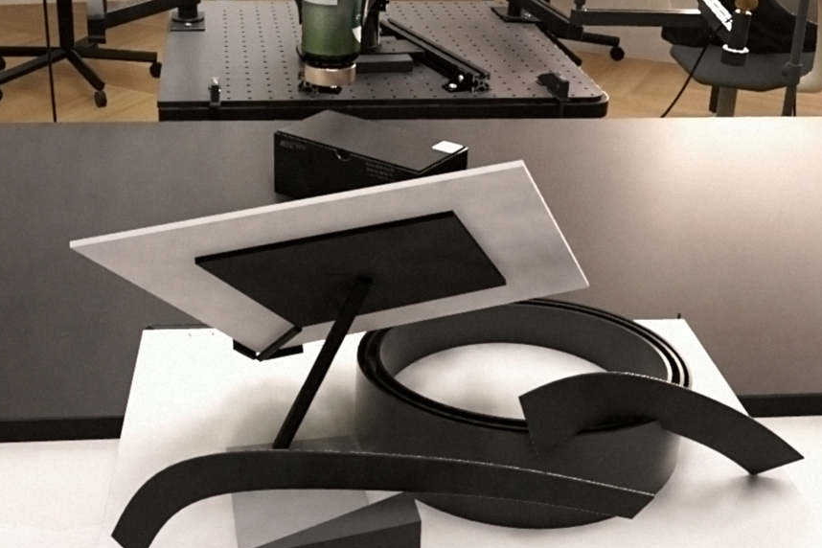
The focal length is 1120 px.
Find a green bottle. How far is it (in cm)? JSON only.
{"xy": [320, 6], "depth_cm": 116.8}
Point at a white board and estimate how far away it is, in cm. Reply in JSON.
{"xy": [542, 268], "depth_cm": 70.3}
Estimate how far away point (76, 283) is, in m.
1.095
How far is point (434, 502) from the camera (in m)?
0.664
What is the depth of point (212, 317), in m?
0.705
